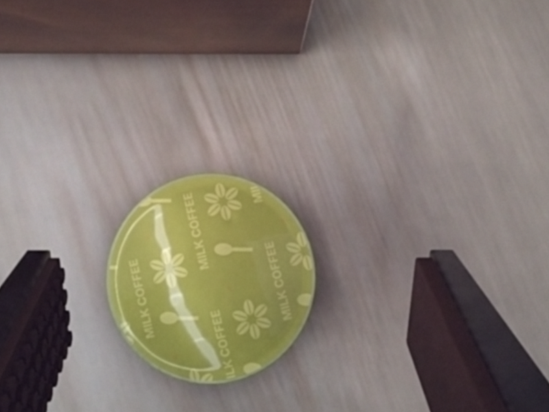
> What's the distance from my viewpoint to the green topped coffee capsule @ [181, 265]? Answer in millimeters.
The depth is 180 mm.
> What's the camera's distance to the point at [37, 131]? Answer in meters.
The point at [37, 131] sits about 0.220 m away.
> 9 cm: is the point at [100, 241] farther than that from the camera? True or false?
true
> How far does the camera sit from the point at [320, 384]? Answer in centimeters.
Somewhere near 21.5 cm.
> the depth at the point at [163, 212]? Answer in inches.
It's roughly 7.2 in from the lens.
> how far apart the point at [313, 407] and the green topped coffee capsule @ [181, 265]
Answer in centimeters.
Around 6.7 cm.
